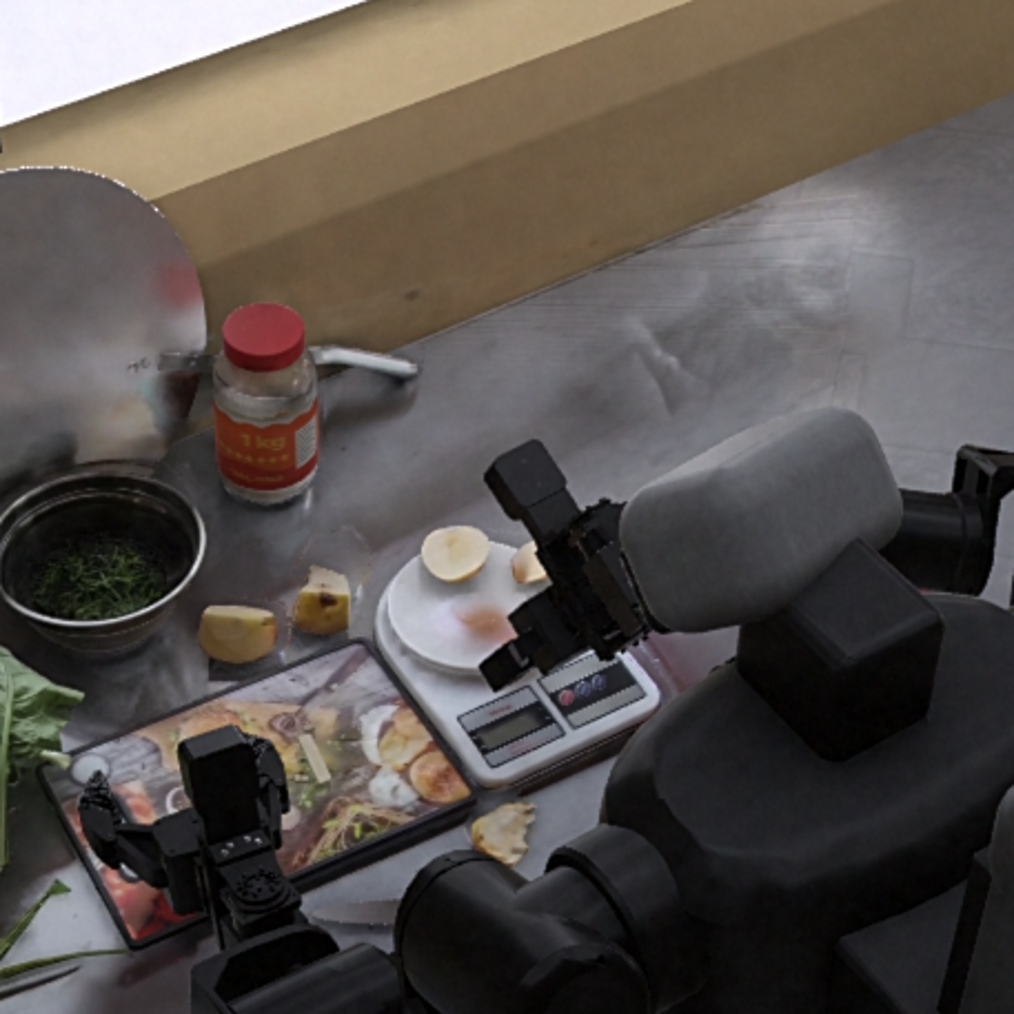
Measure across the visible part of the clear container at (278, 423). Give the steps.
Physical span ≈ 9.2 cm
Endpoints: (215, 425), (317, 423)
Span in pixels = √((317 - 215)² + (425 - 423)²) = 102 px
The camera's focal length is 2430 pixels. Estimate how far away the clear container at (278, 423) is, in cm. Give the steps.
Depth = focal length · physical span / span in pixels = 2430 · 9.2 / 102 = 219.2 cm
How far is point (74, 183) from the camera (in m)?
2.100
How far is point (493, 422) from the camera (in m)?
2.329
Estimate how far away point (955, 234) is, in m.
2.549
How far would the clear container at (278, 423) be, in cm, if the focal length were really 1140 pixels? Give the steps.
Depth = focal length · physical span / span in pixels = 1140 · 9.2 / 102 = 102.8 cm
